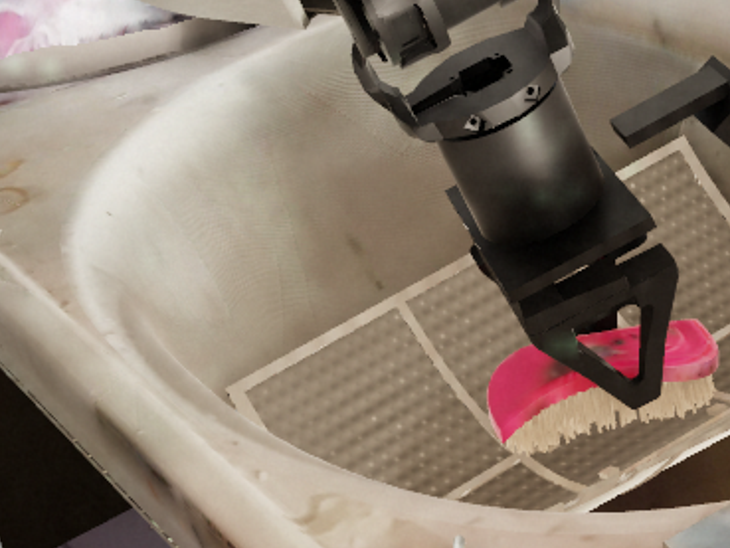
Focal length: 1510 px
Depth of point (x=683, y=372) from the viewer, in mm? Looks like 667 mm.
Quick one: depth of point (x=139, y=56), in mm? About 824 mm.
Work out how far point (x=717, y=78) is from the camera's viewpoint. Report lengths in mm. Depth: 626 mm.
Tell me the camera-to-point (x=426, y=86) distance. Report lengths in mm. 623 mm or so.
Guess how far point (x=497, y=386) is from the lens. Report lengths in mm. About 680 mm from the camera.
